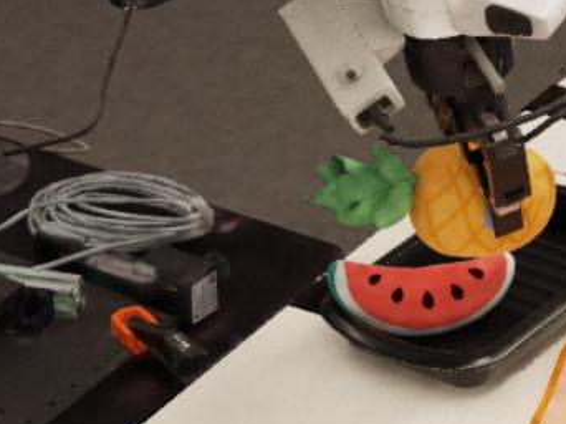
| the watermelon toy at pixel column 474, row 292 camera distance | 2.50 metres |
| pixel column 525, row 163 camera distance | 2.31 metres |
| the pineapple plush toy at pixel column 432, row 207 camera distance | 2.38 metres |
| pixel column 48, row 267 camera distance | 2.63 metres |
